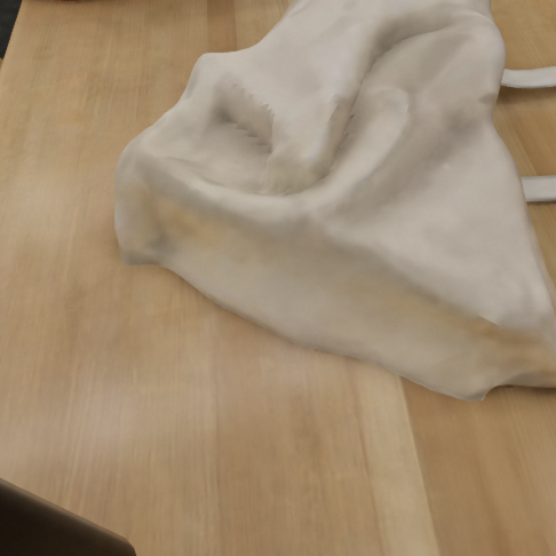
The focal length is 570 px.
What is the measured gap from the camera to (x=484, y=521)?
27.7 centimetres

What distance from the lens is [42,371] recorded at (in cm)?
33.9

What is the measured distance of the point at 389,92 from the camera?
0.330 metres

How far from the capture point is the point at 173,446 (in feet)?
1.012

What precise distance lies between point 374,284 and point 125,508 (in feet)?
0.563

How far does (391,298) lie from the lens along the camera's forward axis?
0.996 ft

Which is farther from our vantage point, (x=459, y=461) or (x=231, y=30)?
(x=231, y=30)

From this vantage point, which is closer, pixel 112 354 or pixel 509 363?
pixel 509 363

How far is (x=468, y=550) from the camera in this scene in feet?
0.887

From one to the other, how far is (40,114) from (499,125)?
0.369 meters

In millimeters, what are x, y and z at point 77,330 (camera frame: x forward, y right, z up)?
(354, -122, -32)

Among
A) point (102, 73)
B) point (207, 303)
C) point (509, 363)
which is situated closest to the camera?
point (509, 363)

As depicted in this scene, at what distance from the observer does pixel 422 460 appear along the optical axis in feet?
0.972

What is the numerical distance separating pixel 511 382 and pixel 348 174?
0.147 m

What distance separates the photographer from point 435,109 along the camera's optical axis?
0.334 meters

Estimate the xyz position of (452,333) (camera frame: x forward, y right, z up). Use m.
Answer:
(0.301, 0.093, -0.030)

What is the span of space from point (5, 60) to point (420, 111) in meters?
0.391

